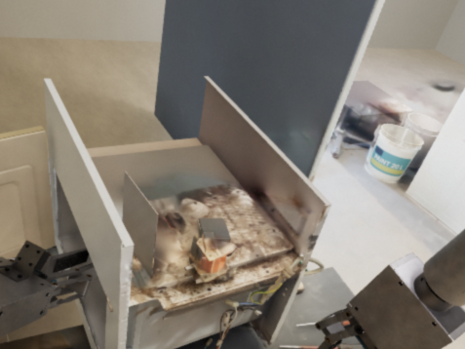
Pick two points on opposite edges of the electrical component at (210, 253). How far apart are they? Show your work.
Physical size ≈ 7.8 cm
Edges: (203, 282), (221, 218)
Apparent size = √((221 − 203)² + (282 − 218)²) = 66 px
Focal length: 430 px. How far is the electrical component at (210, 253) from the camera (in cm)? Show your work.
Distance from the camera = focal length × physical size ÷ apparent size = 430 × 7.8 ÷ 66 = 50.8 cm
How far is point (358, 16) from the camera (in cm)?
132.8
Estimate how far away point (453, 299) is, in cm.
35.3
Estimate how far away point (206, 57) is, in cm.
216.1
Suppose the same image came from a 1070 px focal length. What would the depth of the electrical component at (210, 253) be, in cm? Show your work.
Distance from the camera = focal length × physical size ÷ apparent size = 1070 × 7.8 ÷ 66 = 126.5 cm
